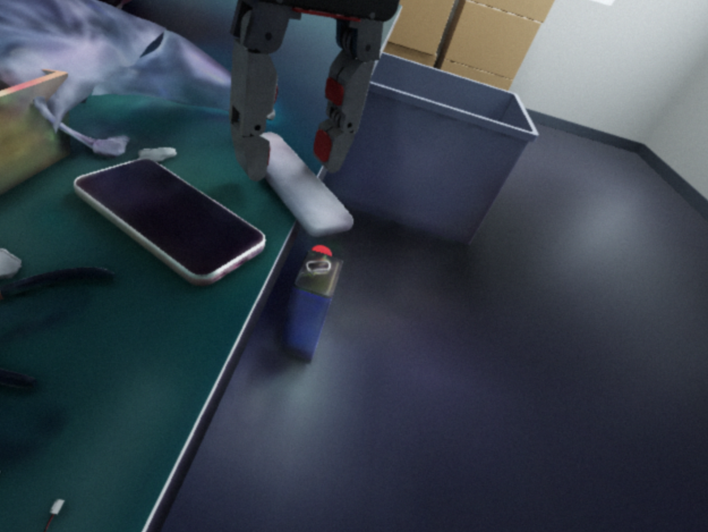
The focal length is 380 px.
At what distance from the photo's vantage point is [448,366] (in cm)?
129.5

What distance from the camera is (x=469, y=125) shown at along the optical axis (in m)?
1.50

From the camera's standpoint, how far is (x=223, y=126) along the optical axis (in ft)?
1.58

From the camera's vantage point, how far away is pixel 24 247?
0.901 feet

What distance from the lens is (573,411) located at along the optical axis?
129.5 centimetres

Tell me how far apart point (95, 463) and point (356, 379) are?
1.02 metres

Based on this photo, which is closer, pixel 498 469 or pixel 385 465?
pixel 385 465

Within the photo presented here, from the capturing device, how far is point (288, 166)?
428 millimetres

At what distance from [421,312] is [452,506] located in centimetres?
62.0

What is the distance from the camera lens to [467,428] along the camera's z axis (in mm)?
1152

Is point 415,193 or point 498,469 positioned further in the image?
point 415,193

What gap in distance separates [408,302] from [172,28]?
111.1 centimetres

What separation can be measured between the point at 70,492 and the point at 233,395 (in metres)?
0.91

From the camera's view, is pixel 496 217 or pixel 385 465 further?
pixel 496 217

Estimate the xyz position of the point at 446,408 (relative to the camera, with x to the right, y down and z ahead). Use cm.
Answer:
(27.7, 42.3, 118.1)

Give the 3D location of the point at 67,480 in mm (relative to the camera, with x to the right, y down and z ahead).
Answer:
(-138, 102, 188)

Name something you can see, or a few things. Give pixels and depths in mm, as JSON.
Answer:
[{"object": "dark phone", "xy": [167, 227], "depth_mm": 309}, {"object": "white rounded bar", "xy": [318, 202], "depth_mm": 390}, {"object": "crumpled plastic bag", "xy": [85, 50], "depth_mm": 356}, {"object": "small blue container", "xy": [303, 321], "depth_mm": 1063}]

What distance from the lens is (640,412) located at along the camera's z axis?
4.477ft
